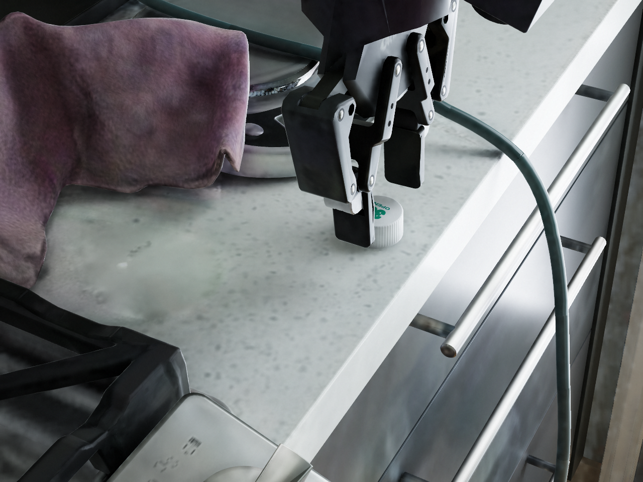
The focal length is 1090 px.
camera-to-spot at pixel [469, 423] minus camera-to-spot at pixel [395, 198]?
0.261 meters
between the spot at pixel [353, 303] and the spot at pixel [447, 466] which is further from camera
the spot at pixel [447, 466]
What depth does the camera see the spot at pixel [37, 59] at?
0.630 meters
